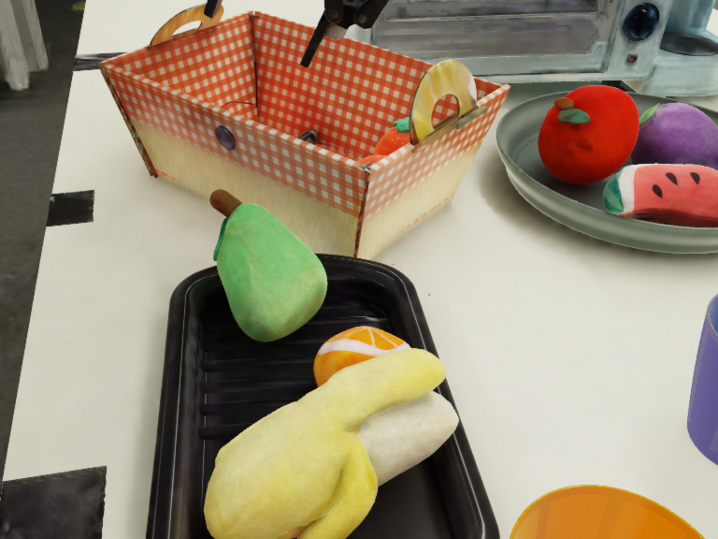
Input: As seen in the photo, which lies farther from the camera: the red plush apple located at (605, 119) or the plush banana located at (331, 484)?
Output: red plush apple
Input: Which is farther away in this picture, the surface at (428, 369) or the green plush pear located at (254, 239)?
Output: green plush pear located at (254, 239)
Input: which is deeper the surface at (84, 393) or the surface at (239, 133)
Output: surface at (239, 133)
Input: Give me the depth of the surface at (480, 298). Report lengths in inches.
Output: 19.6
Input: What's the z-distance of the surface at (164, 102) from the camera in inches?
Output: 20.9
